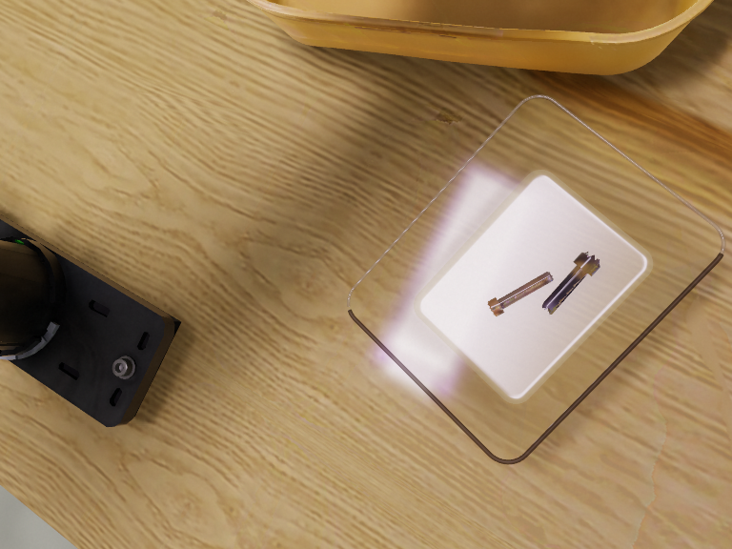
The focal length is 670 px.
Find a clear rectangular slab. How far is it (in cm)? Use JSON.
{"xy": [576, 195], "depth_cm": 33.5}
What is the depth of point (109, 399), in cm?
37.0
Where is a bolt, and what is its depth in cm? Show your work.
Location: (495, 303)
Edge pixels: (491, 310), (550, 274)
Span in the image = √((550 - 491)² + (310 - 274)²) = 69 px
Physical span ≈ 3.4 cm
Depth = focal length · physical span / span in the image = 670 · 3.4 / 69 = 33.0 cm
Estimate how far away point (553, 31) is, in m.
0.287
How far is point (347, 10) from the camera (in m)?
0.382
